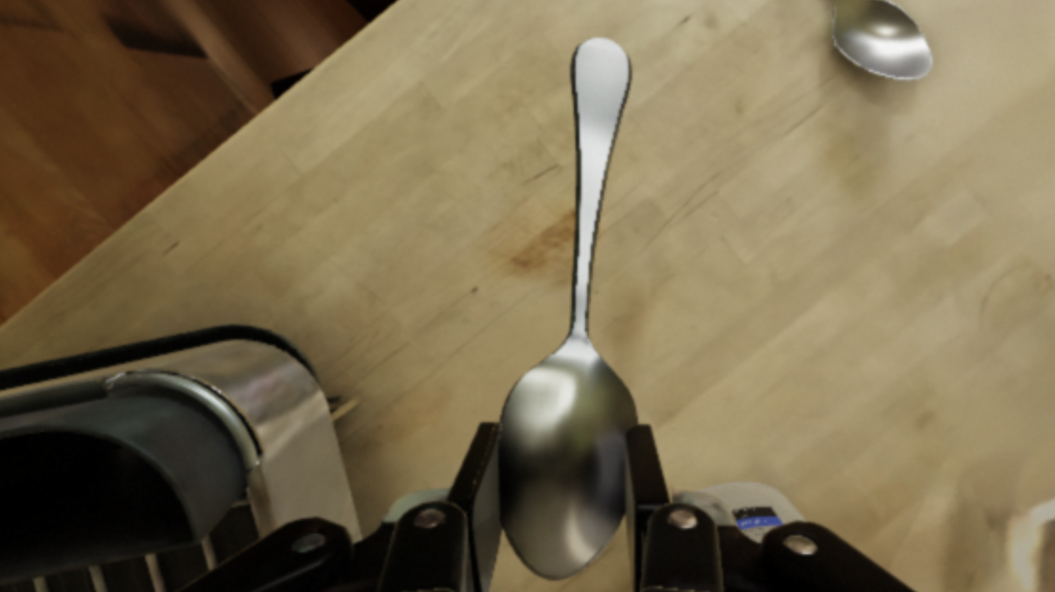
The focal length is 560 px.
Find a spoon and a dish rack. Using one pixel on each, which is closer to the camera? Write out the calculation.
Spoon: pixel (584, 485), depth ≈ 12.9 cm
Dish rack: pixel (284, 400), depth ≈ 25.7 cm
Comparison: 12.9 < 25.7
Closer: spoon
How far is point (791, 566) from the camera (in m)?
0.09
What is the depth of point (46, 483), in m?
0.25
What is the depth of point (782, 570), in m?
0.09
